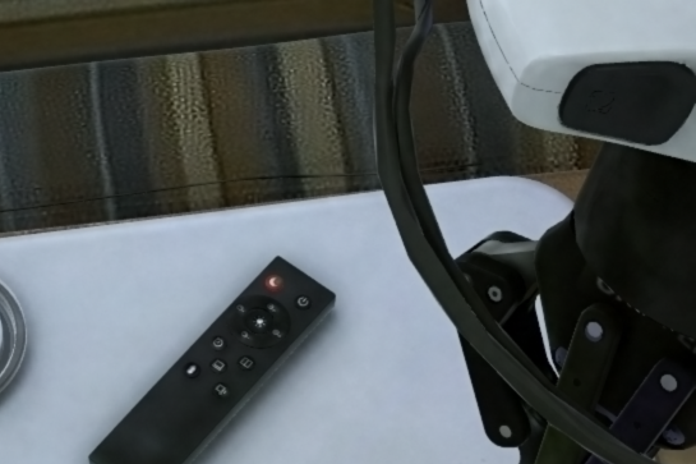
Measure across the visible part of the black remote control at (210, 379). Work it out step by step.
Real size ≈ 4.0 cm
Edges: (183, 354), (241, 407)
Size in the image = √((241 − 183)² + (407 − 354)²) = 79 px
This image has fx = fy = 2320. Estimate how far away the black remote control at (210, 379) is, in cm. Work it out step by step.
Depth = focal length × real size / size in the image = 2320 × 4.0 / 79 = 117.5 cm
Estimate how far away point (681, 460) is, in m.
1.20
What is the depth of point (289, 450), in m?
1.15
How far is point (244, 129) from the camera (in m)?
1.31
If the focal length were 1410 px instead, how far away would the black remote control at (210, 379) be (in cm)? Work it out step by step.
Depth = focal length × real size / size in the image = 1410 × 4.0 / 79 = 71.4 cm
